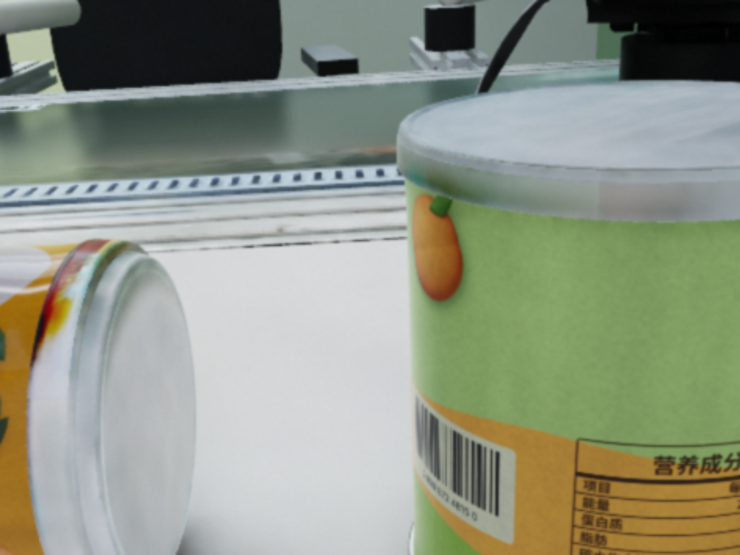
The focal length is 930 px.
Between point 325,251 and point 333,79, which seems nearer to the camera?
point 325,251

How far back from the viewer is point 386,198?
1.483ft

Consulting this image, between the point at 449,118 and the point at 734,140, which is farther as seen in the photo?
the point at 449,118

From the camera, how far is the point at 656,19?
40.0cm

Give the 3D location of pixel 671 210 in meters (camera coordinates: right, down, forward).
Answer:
(0.037, -0.008, 0.118)

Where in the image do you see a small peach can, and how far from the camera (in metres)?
(613, 515), 0.135 metres

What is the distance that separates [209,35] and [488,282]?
184.2 cm

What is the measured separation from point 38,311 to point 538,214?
7.8 centimetres

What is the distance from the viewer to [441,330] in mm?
145

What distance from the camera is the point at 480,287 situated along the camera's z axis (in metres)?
0.135

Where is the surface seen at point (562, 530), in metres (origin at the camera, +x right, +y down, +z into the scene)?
(0.029, 0.038, 0.139)

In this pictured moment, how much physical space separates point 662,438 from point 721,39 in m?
0.300

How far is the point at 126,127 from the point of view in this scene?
722 mm

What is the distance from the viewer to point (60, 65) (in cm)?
183.8

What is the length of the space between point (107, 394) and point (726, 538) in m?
0.096

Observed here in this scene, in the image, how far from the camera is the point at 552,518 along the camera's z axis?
139 mm

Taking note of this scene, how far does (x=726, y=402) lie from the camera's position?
0.128 metres

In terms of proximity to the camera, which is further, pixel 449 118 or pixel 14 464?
pixel 449 118
